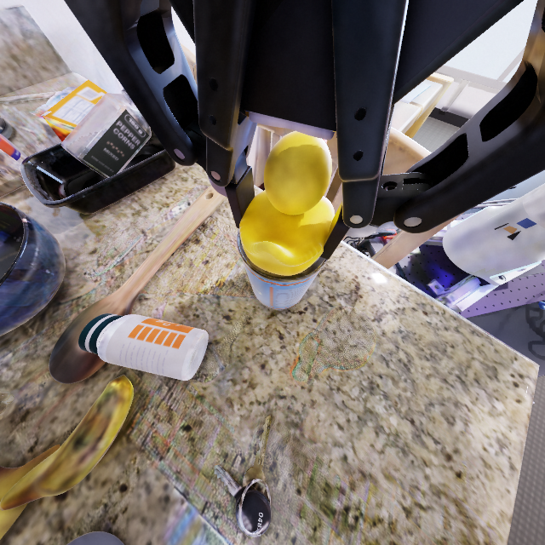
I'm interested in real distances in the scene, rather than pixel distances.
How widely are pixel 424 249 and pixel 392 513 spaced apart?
22.64 inches

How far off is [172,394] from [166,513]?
0.290 feet

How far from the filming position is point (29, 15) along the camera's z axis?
0.402 metres

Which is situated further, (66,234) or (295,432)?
(66,234)

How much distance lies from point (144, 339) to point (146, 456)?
0.117 metres

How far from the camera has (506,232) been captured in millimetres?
327

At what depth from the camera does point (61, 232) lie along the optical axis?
0.264 meters

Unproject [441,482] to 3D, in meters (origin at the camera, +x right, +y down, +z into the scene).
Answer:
(0.159, 0.198, 0.156)

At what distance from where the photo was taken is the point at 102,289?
228mm

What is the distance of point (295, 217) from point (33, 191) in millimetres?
394

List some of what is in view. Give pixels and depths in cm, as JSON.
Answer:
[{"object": "yellow rubber duck", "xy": [297, 228], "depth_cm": 9.8}]

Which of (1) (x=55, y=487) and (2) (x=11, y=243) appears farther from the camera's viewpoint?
(2) (x=11, y=243)

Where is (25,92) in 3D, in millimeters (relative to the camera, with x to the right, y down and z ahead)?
(-655, -477, 439)

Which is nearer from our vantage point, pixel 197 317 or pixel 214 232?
pixel 197 317

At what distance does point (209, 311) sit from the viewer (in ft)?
0.713

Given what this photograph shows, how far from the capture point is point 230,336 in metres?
0.205

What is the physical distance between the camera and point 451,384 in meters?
0.187

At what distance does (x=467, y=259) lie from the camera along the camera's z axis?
0.389 meters
